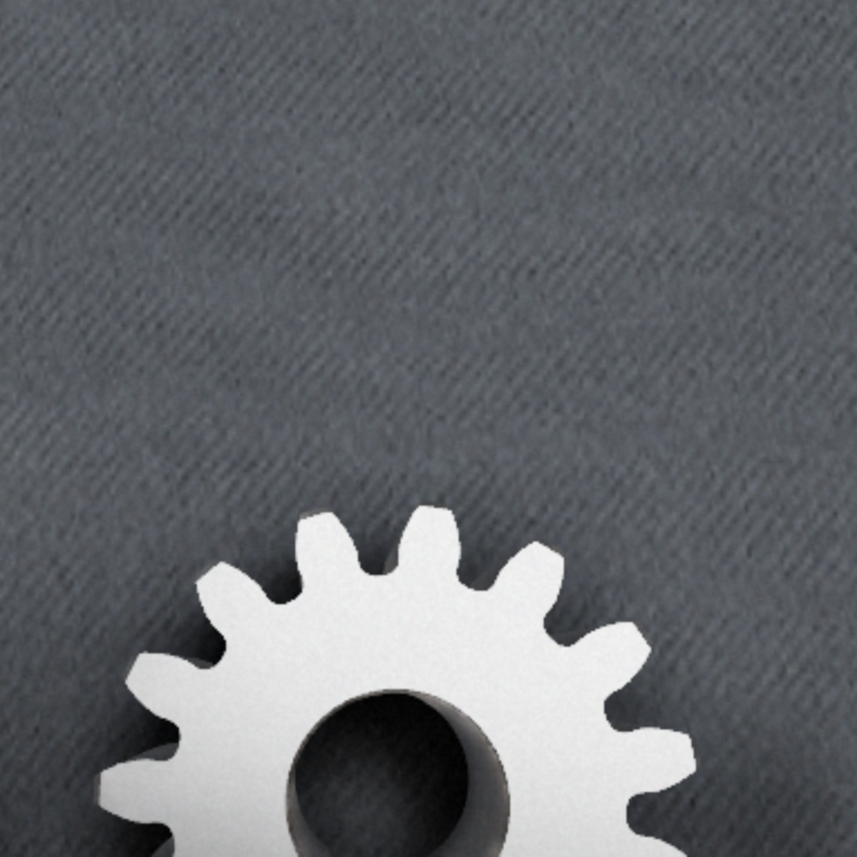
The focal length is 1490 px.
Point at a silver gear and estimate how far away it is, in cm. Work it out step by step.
Pixel: (560, 784)
Opposite edges: (123, 679), (630, 679)
Span in the image = 630 - 123 = 507 px
Physical span ≈ 3.6 cm
Depth = focal length × physical span / span in the image = 1490 × 3.6 / 507 = 10.6 cm
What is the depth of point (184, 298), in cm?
13.7
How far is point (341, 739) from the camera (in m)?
0.13
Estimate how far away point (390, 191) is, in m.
0.14
